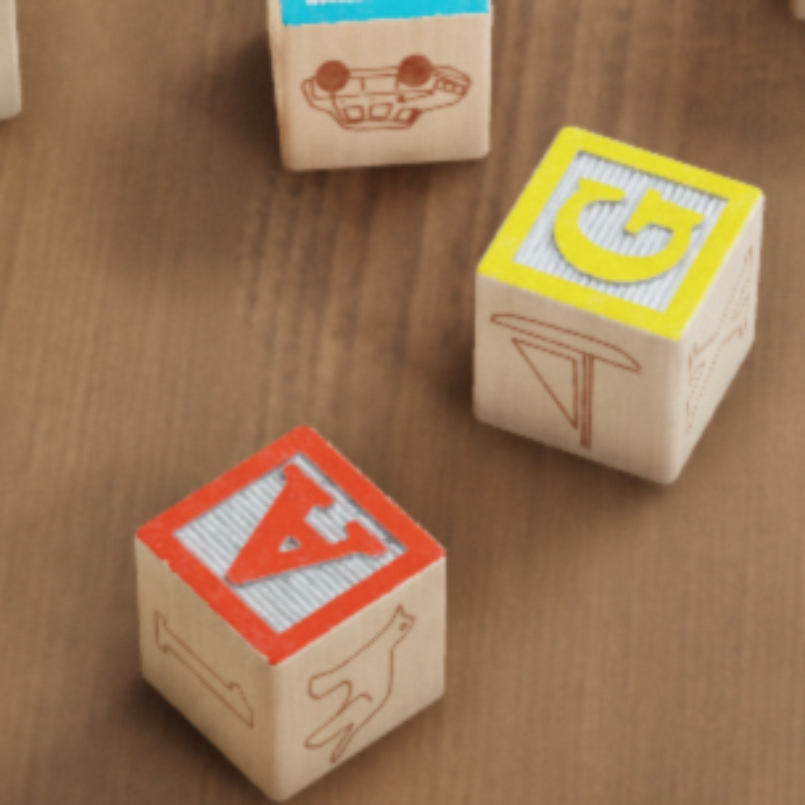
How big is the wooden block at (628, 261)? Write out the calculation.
Actual size ≈ 4.2 cm
Edge pixels: (566, 451), (664, 156)
Apparent size = √((664 - 566)² + (451 - 156)²) = 311 px
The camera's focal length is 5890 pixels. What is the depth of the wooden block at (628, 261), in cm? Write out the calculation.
Depth = focal length × actual size / apparent size = 5890 × 4.2 / 311 = 79.5 cm
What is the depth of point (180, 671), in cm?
76.6
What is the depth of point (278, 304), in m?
0.82
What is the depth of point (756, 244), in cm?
79.3
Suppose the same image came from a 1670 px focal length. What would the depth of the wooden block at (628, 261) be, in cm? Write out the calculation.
Depth = focal length × actual size / apparent size = 1670 × 4.2 / 311 = 22.6 cm
